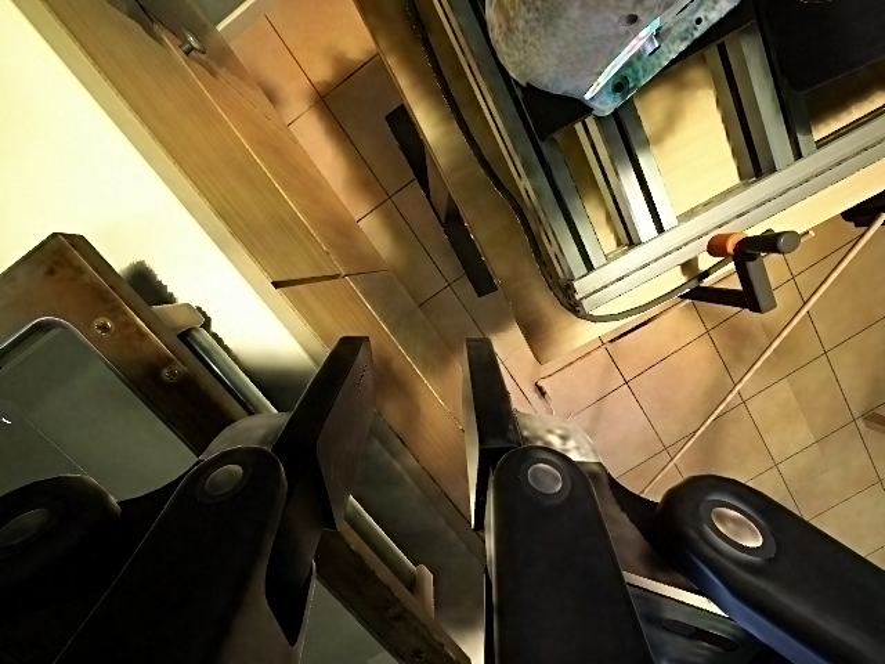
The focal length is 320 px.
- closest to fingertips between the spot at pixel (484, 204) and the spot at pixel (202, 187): the spot at pixel (202, 187)
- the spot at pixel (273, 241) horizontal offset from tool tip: 16 cm left
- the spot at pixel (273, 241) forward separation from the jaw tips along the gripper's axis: 24 cm
